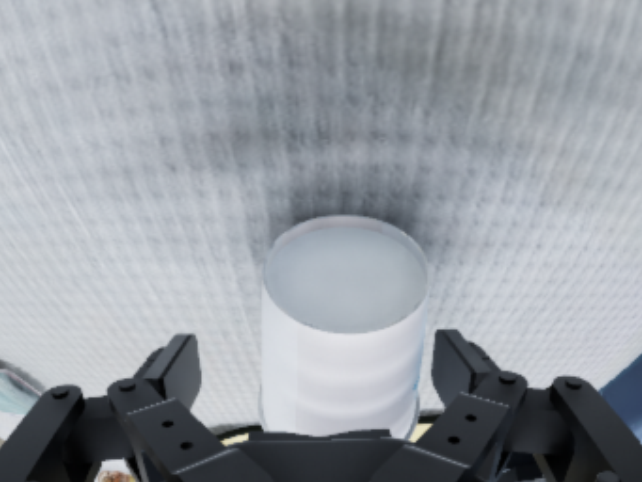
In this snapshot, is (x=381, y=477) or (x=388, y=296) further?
(x=388, y=296)

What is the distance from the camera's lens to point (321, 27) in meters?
0.099

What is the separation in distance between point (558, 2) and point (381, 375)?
11.7 centimetres

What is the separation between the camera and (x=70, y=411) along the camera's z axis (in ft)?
0.281

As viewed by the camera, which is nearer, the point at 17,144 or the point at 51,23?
the point at 51,23

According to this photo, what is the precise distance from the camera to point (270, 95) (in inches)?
4.48

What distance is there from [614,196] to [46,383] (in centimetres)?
37.4

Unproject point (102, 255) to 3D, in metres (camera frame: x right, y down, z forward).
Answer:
(-0.091, 0.004, 0.162)

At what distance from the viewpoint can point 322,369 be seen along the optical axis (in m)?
0.119

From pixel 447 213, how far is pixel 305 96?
6.6 centimetres

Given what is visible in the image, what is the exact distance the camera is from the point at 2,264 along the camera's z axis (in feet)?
0.535

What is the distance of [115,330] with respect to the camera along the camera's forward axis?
20.6cm

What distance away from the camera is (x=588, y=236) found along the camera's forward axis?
15.5cm

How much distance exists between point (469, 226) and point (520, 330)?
93 millimetres

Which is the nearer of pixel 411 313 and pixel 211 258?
pixel 411 313

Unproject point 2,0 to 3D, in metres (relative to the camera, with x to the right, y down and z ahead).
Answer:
(-0.085, -0.069, 0.081)

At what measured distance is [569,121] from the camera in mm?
116
